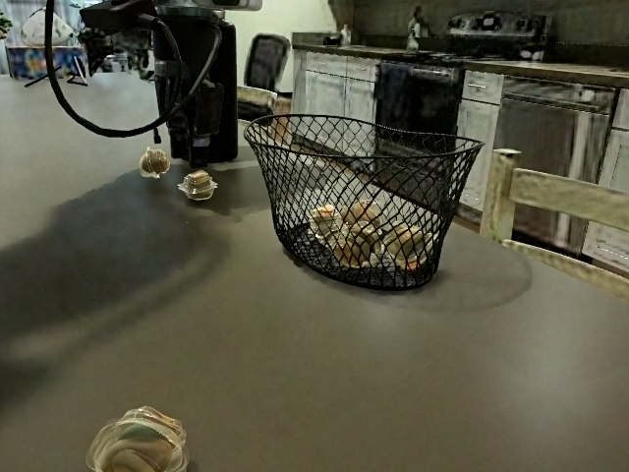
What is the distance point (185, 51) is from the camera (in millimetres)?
588

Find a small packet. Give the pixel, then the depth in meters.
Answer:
(195, 188), 0.585 meters

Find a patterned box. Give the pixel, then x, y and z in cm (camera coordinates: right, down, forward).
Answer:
(19, 57), at (-96.3, -58.2, 169.5)

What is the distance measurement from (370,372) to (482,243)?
0.248 meters

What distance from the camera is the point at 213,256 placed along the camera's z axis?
46.6 centimetres

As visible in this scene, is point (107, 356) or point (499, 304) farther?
point (499, 304)

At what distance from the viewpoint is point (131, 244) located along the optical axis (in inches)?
19.03

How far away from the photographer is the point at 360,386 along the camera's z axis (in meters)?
0.304

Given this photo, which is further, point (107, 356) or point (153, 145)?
point (153, 145)

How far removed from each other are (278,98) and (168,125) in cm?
64.1

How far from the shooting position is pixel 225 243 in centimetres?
49.4

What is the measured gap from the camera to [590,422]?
0.285 m

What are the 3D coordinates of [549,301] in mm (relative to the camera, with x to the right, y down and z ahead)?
(180, 50, 411)

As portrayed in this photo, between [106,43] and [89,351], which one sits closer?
[89,351]

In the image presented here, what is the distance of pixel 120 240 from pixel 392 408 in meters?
0.315

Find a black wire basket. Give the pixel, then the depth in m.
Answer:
(435,258), 0.437 m

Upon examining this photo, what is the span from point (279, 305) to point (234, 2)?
35.4 cm

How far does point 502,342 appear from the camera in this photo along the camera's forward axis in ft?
1.161

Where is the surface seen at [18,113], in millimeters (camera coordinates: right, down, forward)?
(-638, -263, 1118)

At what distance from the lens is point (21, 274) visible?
41.8 cm
